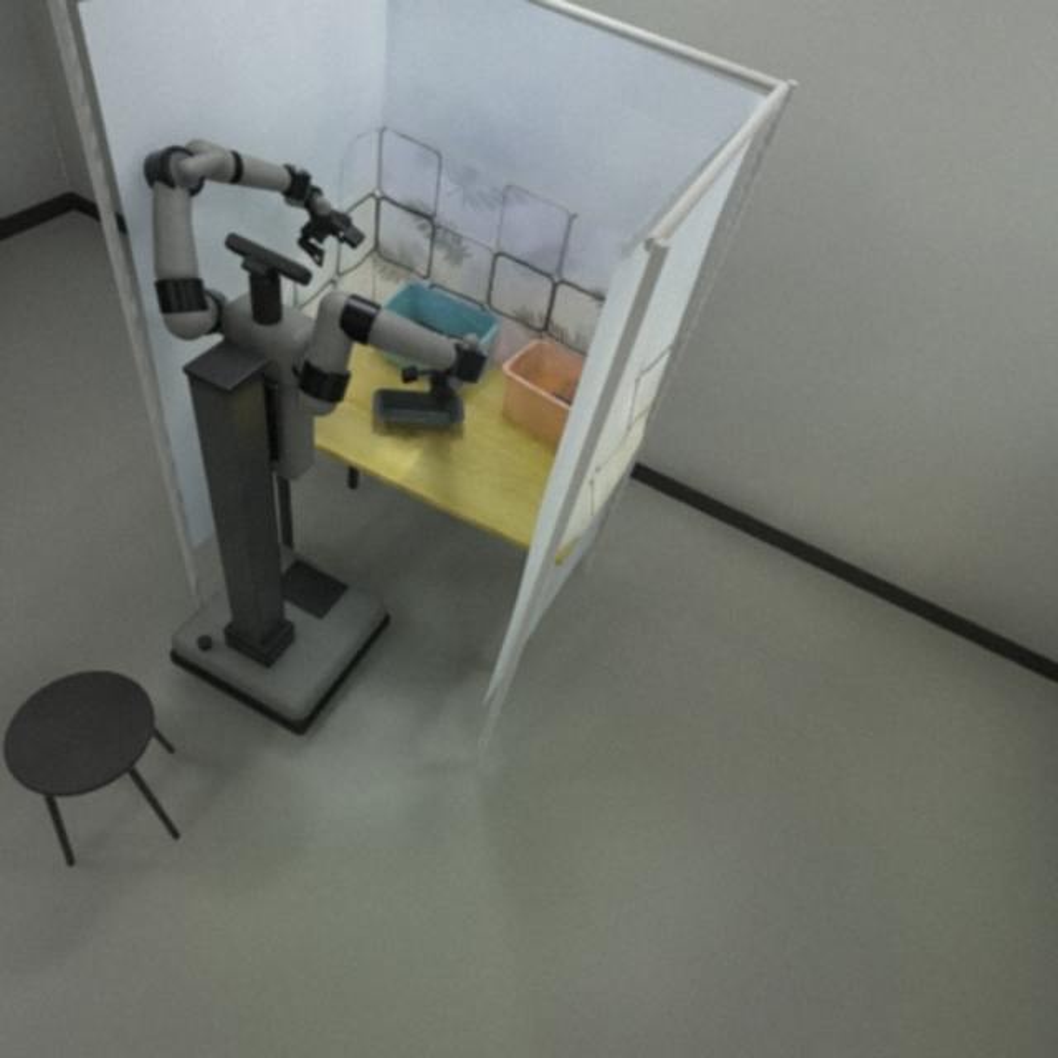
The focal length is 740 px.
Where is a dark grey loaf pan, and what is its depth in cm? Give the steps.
Pixel: (422, 409)
Edges: (372, 407), (464, 413)
Size in the image = sqrt((464 - 372)^2 + (413 - 407)^2) = 92 px
Actual size: about 25.6 cm
Distance = focal length * actual size / size in the image = 740 * 25.6 / 92 = 205.9 cm
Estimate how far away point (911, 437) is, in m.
2.614
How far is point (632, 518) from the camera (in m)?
3.120
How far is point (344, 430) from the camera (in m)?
2.059
